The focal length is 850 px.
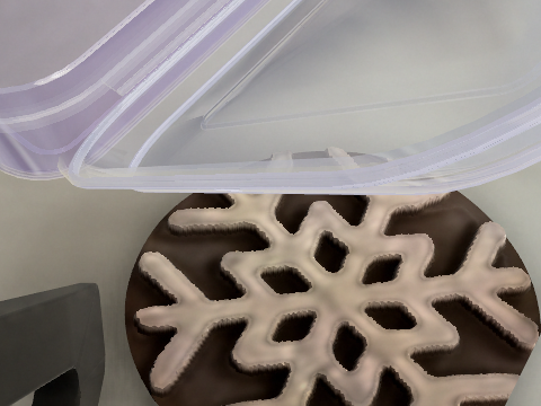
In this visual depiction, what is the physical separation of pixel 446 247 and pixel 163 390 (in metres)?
0.049

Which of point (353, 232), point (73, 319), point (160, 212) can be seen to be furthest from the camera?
point (160, 212)

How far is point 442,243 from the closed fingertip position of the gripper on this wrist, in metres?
0.019

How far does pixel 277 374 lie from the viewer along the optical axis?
0.123 meters

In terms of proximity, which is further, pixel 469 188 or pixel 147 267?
pixel 469 188

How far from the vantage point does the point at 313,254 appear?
0.131m

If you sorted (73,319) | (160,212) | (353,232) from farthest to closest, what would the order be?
1. (160,212)
2. (353,232)
3. (73,319)

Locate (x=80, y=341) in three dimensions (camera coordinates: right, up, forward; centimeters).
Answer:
(-2.5, -1.8, 11.4)

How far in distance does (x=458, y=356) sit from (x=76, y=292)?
56 millimetres

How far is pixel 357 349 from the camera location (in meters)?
0.125

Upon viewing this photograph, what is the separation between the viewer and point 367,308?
0.127 m

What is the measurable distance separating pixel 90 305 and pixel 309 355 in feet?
0.104

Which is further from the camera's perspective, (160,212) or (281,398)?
(160,212)

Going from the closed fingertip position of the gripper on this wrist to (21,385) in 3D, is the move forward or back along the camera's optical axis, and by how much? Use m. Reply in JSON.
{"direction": "back", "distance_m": 0.033}

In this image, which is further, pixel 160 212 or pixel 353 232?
pixel 160 212

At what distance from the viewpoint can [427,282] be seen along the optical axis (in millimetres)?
128

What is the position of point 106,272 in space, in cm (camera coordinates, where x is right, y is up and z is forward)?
(-3.0, -1.3, 15.8)

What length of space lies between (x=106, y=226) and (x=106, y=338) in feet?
0.074

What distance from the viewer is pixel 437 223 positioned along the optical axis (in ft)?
0.445

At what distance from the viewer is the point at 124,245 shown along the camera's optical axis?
161 millimetres

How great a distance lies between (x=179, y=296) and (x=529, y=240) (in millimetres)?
72

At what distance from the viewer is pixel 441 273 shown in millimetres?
131

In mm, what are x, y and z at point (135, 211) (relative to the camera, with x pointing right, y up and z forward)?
(-26, -2, 164)

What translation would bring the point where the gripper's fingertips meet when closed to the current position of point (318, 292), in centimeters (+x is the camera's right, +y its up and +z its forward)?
(-0.7, 0.4, 0.1)

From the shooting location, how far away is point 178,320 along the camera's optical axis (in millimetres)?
125

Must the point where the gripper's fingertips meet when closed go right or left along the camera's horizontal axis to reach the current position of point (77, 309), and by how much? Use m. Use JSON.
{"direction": "left", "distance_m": 0.039}
